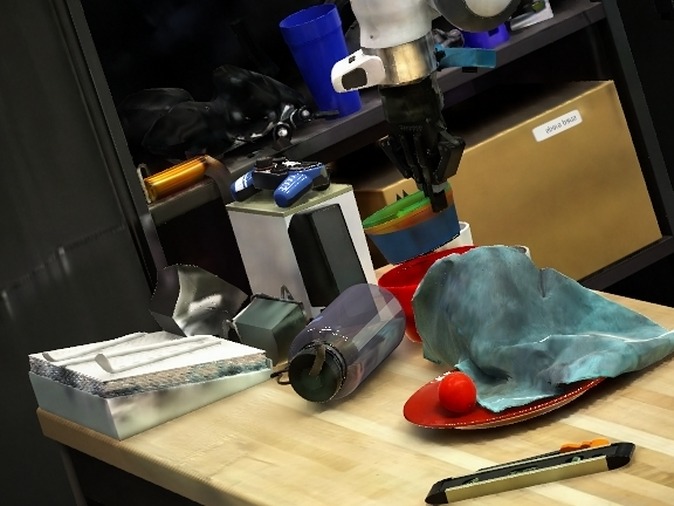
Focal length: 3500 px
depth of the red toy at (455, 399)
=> 13.0 feet
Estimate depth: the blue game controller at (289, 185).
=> 14.8 feet
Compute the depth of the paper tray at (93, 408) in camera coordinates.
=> 14.2 feet
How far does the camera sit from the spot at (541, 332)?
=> 13.2 feet
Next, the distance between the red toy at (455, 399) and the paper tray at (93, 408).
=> 1.9 feet
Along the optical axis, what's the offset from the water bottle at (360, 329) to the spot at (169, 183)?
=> 2.5 feet
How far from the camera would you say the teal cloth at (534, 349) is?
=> 13.1 feet
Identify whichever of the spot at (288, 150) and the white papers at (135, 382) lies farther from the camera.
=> The spot at (288, 150)
